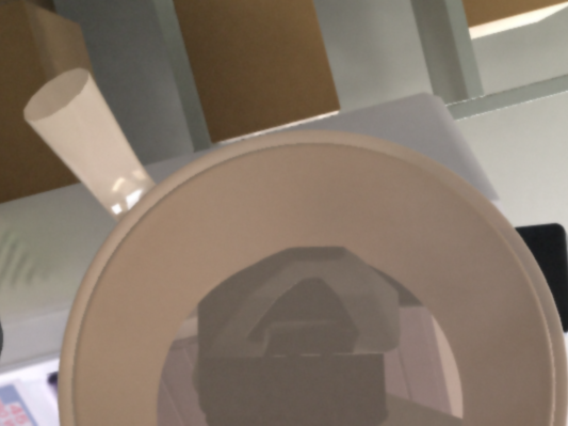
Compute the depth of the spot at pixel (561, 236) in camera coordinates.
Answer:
The distance from the camera to the spot at pixel (561, 236) is 30.4 cm.
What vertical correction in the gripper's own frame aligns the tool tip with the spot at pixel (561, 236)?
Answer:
The up/down move of the end effector in its own frame that lines it up with the spot at pixel (561, 236) is 9.5 cm down.
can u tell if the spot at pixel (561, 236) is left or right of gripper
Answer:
In the photo, the spot at pixel (561, 236) is found to the right of the gripper.
